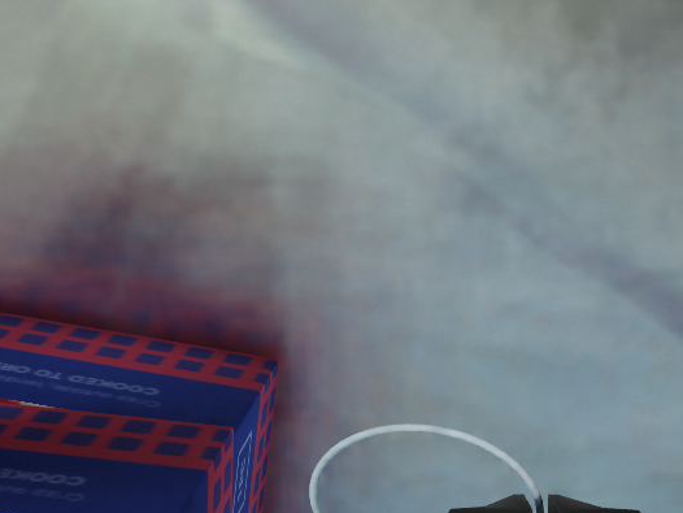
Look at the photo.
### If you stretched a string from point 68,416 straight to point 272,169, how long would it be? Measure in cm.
approximately 8.3 cm

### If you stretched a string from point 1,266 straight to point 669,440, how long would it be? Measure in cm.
approximately 18.8 cm

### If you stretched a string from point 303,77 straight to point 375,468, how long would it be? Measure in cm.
approximately 11.0 cm

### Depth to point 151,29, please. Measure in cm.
approximately 34.2 cm

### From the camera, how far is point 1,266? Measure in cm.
approximately 36.7 cm

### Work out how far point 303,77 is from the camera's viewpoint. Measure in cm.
approximately 33.9 cm

